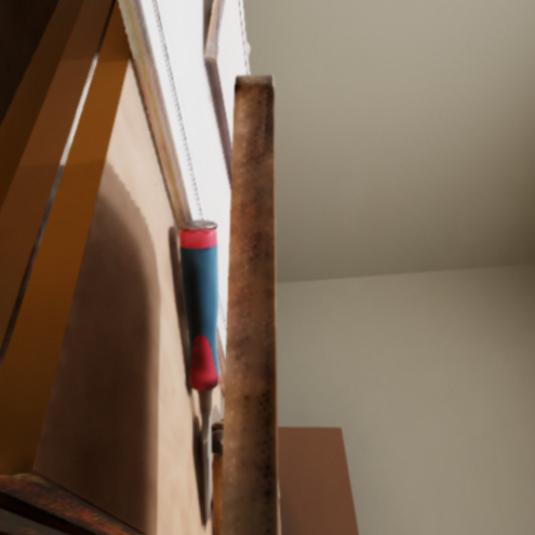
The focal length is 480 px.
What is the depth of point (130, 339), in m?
0.249
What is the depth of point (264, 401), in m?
0.125
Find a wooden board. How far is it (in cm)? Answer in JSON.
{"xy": [241, 482], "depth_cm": 11.7}
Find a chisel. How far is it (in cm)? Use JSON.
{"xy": [205, 273], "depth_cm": 36.1}
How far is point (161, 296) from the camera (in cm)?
32.2
